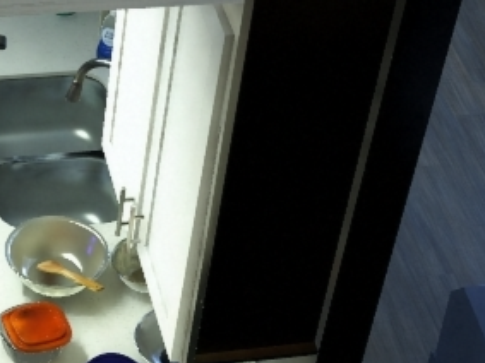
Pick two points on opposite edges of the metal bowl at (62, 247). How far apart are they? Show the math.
Actual size ≈ 28.0 cm
Edge pixels: (5, 255), (109, 255)
Size in pixels = 109 - 5 = 104 px
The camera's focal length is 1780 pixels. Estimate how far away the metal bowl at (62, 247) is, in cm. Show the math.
Depth = focal length × actual size / size in pixels = 1780 × 28.0 / 104 = 479.2 cm
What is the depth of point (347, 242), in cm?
380.6
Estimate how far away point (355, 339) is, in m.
4.046
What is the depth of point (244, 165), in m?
3.628
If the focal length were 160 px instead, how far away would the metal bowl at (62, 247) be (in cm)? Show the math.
Depth = focal length × actual size / size in pixels = 160 × 28.0 / 104 = 43.1 cm
